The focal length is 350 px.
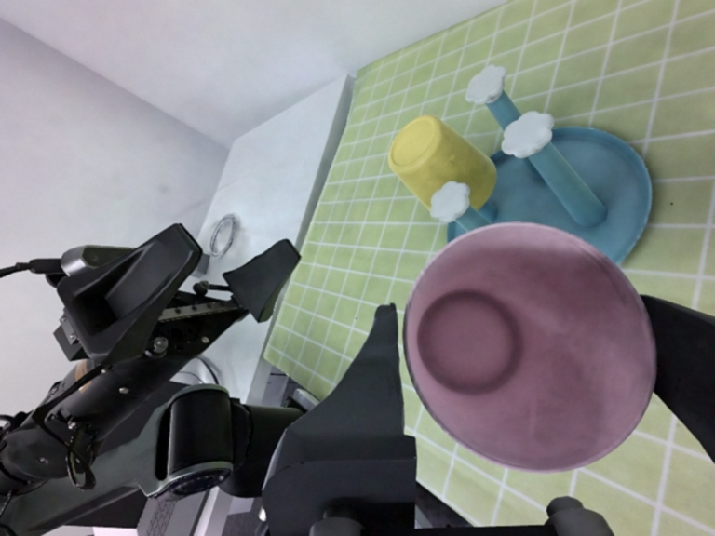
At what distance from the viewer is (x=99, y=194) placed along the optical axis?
1239 millimetres

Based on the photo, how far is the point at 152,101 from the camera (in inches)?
51.75

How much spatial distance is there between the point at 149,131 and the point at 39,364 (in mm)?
900

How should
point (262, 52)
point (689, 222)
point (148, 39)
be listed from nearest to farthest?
point (689, 222) < point (262, 52) < point (148, 39)

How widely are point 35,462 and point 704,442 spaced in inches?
15.21

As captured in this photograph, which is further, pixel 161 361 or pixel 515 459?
pixel 161 361

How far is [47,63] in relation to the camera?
1139 mm

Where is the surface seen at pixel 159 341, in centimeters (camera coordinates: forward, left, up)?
(21.2, 12.1, -4.5)

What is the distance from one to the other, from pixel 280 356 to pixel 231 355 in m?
0.179

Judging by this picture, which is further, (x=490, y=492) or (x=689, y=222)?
(x=490, y=492)

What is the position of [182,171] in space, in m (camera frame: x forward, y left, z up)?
(1.421, 0.718, 0.394)

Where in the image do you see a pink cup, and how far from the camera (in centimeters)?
(503, 338), 18.3 centimeters

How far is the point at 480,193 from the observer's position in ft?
1.039

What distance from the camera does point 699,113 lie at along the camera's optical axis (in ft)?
0.909

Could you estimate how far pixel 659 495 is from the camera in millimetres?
226

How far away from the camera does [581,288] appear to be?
128 mm

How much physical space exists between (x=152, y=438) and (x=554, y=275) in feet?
1.351

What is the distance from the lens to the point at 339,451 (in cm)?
4.9
